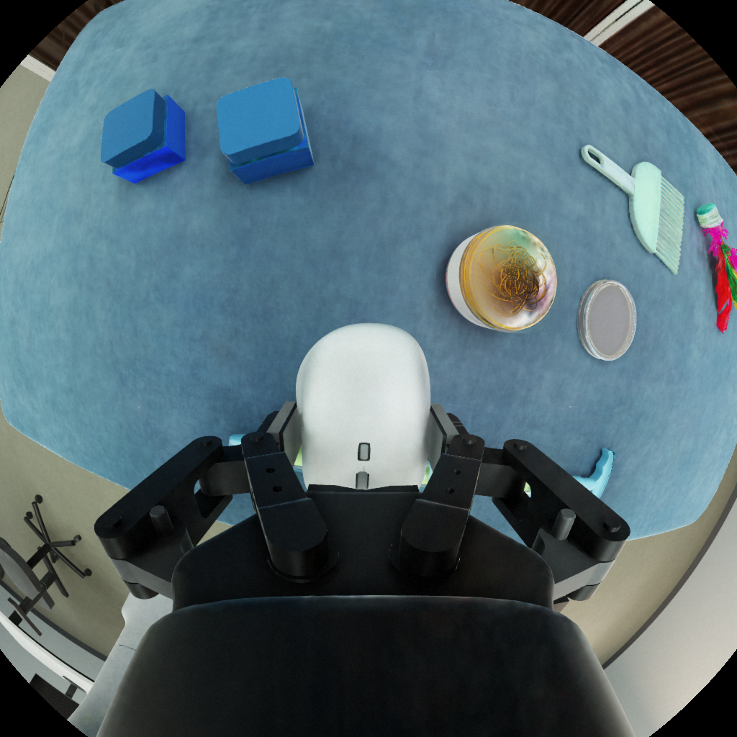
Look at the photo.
Q: Please give distance of the pale green hand brush at x=645, y=193 from the jar at x=504, y=278. Answer in a sentence.
A: The 3D distance between the pale green hand brush at x=645, y=193 and the jar at x=504, y=278 comes to 262 mm.
Q: How far apart, point to point, are the colourful feathery ornament at x=723, y=318 and pixel x=635, y=414? Answer in a sentence.
A: The colourful feathery ornament at x=723, y=318 and pixel x=635, y=414 are 254 mm apart.
Q: Which is at a greater distance from the camera, the blue cube at x=147, y=124 or the colourful feathery ornament at x=723, y=318? Answer in a sentence.
A: In terms of distance to the camera, between the blue cube at x=147, y=124 and the colourful feathery ornament at x=723, y=318 the larger belongs to the colourful feathery ornament.
Q: Depth reading at the white computer mouse at x=381, y=396? Answer in a sentence.
A: The white computer mouse at x=381, y=396 appears at a camera distance of 118 mm.
Q: How far from the camera would you say the jar at x=504, y=278 is? Answer in a sentence.
A: The image puts the jar at x=504, y=278 at a depth of 197 mm.
Q: Please determine how far apart pixel x=152, y=214 and the blue cube at x=147, y=124 are. Answer in a sentence.
A: The distance separating pixel x=152, y=214 and the blue cube at x=147, y=124 is roughly 90 mm.
